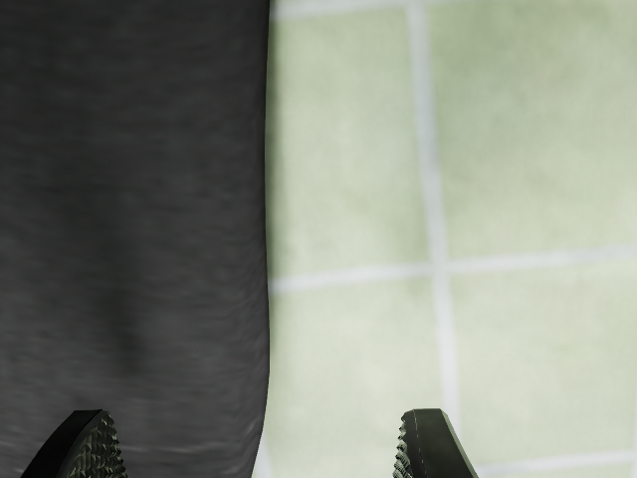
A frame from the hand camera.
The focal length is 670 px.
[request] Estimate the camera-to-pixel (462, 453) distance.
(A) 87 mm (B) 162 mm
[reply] (A)
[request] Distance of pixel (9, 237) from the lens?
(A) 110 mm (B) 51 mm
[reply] (A)
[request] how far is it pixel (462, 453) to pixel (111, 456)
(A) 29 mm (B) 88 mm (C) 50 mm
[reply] (C)
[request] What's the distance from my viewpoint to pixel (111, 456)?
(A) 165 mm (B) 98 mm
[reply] (B)
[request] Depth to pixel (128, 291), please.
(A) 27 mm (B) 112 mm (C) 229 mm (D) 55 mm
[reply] (B)
